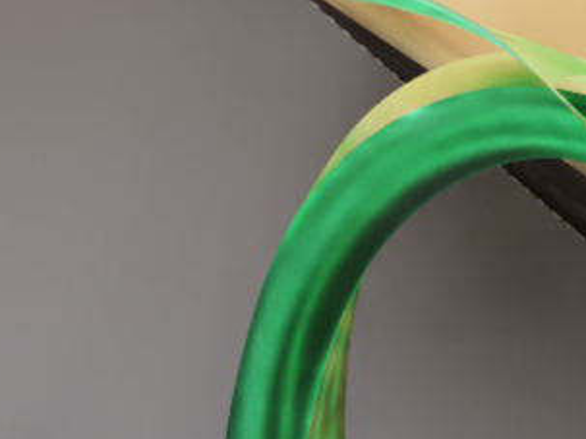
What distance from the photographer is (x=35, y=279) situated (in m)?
0.212

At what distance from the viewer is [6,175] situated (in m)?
0.210

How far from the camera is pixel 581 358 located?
20.5 cm

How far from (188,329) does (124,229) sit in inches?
0.58

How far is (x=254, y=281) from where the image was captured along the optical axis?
0.208 m

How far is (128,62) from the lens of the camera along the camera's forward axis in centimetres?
20.5

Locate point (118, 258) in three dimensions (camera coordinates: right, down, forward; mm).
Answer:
(-21, 5, 210)

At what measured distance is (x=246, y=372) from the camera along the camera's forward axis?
0.127 meters

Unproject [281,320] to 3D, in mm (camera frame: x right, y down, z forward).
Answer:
(-1, 8, 126)

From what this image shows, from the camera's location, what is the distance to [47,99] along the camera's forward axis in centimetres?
20.7

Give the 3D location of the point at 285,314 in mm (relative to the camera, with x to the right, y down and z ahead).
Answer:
(-1, 7, 125)

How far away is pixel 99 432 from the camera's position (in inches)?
8.44

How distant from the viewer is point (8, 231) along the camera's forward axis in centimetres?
21.1
